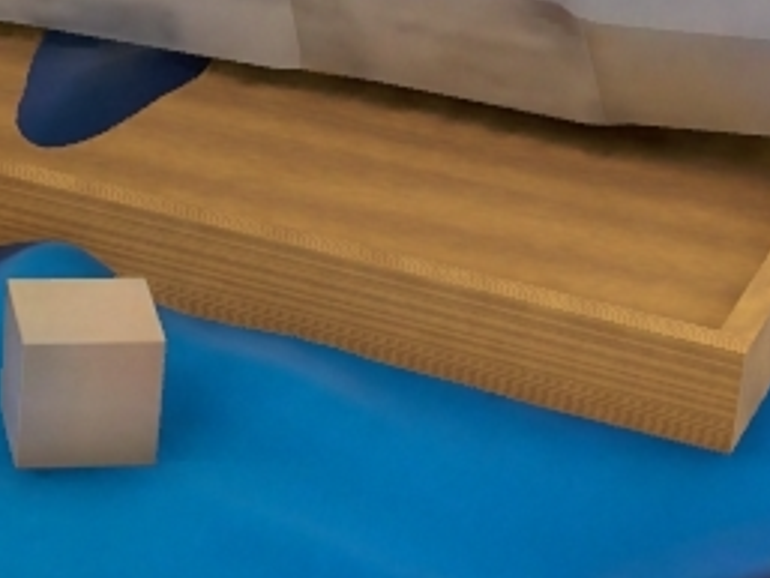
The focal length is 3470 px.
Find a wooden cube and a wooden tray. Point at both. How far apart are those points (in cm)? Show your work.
Wooden cube: pixel (58, 354), depth ≈ 72.0 cm
Wooden tray: pixel (325, 274), depth ≈ 78.7 cm
Offset in the image plane ≈ 5.3 cm
Depth offset = 78.7 - 72.0 = 6.7 cm
Distance = √(offset in the image plane² + depth offset²) = √(5.3² + 6.7²) = 8.5 cm
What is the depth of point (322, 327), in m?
0.792
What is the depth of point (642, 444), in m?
0.770
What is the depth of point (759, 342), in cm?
77.5
